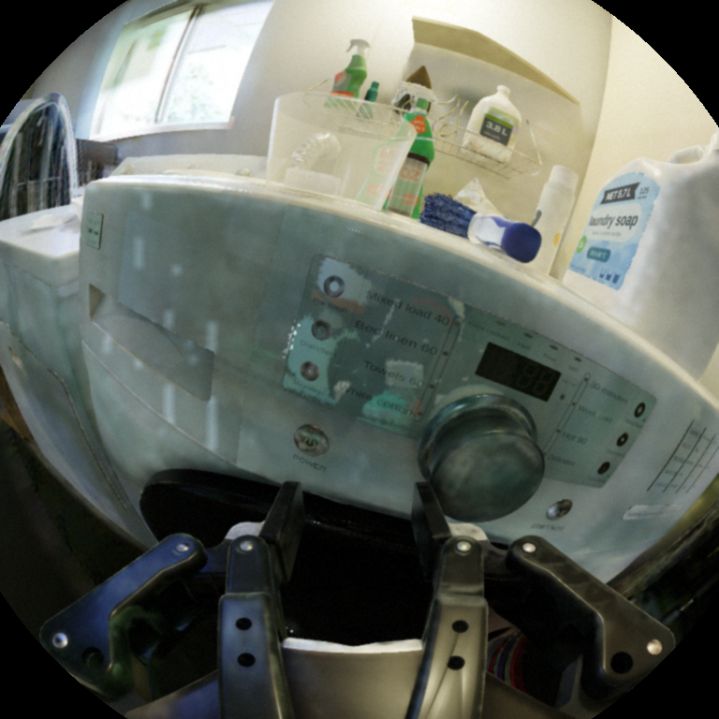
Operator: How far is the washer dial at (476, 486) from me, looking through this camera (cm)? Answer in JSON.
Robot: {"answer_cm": 10.3}
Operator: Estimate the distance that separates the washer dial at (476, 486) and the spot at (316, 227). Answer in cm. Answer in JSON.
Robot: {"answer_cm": 12.3}
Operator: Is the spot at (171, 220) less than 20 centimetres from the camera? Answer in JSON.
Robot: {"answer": true}
